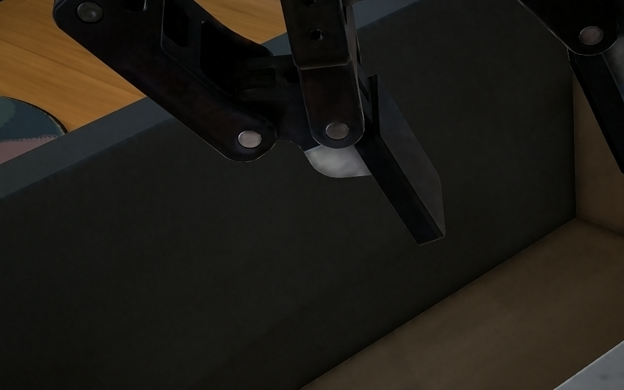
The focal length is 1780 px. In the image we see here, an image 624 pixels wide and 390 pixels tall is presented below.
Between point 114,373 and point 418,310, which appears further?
point 418,310

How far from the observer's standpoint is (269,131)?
389 millimetres

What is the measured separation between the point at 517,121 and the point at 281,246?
13.8 centimetres

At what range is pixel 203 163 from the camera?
0.643 meters

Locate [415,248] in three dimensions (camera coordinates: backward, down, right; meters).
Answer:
(-0.743, 0.022, 0.043)

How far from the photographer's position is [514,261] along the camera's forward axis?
78.7 centimetres

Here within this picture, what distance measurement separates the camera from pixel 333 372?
0.725 m

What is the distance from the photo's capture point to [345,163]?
1.325 ft

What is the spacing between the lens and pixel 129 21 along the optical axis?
36.8cm

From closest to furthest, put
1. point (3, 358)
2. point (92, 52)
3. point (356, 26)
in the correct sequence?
point (92, 52) → point (3, 358) → point (356, 26)

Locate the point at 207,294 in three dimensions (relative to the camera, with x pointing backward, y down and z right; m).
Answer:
(-0.664, 0.037, -0.039)

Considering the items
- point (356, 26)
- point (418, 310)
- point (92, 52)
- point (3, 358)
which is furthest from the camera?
point (418, 310)

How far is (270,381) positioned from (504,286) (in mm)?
124

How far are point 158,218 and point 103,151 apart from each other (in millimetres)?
39

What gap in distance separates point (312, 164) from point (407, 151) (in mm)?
24

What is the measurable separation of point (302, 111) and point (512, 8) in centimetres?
36.3

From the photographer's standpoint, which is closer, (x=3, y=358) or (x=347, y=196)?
(x=3, y=358)

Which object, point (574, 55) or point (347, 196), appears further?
point (347, 196)

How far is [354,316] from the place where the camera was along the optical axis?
72.8 cm

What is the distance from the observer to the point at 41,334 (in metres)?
0.614

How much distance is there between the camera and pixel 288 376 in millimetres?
710

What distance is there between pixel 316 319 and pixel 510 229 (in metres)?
0.118

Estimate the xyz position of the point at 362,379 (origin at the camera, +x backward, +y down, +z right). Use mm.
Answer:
(-718, 74, 20)
